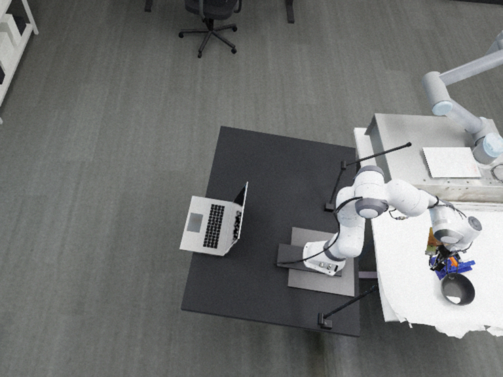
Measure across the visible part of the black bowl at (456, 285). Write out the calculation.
Real size ≈ 18.2 cm
Edges: (440, 289), (474, 289)
Size in pixels = 474 - 440 = 34 px
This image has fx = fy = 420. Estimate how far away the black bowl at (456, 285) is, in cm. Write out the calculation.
Distance from the camera = focal length * real size / size in pixels = 420 * 18.2 / 34 = 224.8 cm
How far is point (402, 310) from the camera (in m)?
2.05
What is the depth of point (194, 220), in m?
2.22
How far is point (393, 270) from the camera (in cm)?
221.8
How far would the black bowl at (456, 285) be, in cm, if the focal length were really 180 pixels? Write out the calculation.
Distance from the camera = focal length * real size / size in pixels = 180 * 18.2 / 34 = 96.4 cm
